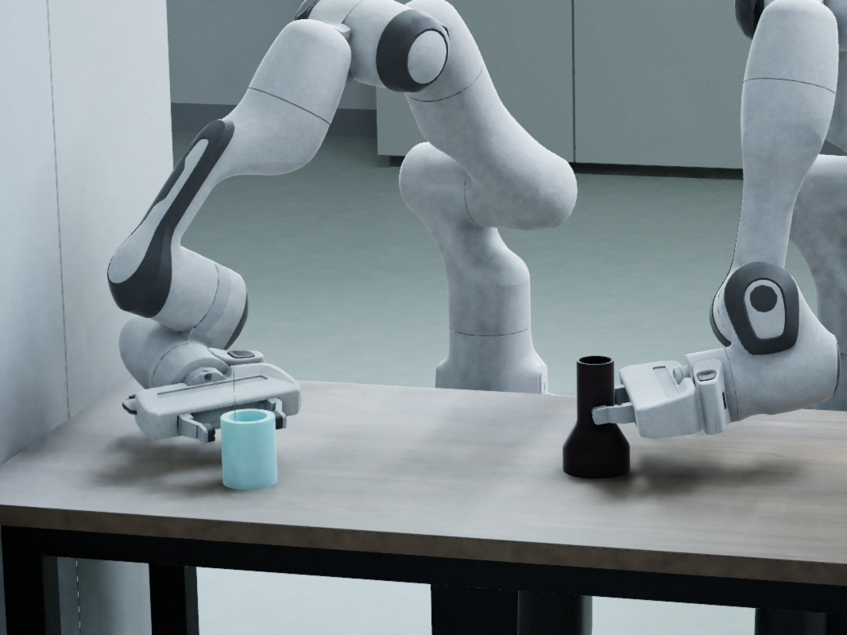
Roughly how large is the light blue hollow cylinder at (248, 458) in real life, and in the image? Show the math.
Actual size ≈ 9.8 cm
Edges: (247, 409), (250, 489)
Size in the image = sqrt((250 - 247)^2 + (489 - 409)^2) = 80 px
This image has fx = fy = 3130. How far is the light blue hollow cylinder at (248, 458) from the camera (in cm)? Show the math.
Depth = focal length * actual size / size in the image = 3130 * 9.8 / 80 = 383.4 cm
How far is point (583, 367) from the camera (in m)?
3.645
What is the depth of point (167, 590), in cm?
410.9
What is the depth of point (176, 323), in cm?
379.1
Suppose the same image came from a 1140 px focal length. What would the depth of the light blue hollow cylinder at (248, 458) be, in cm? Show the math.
Depth = focal length * actual size / size in the image = 1140 * 9.8 / 80 = 139.7 cm
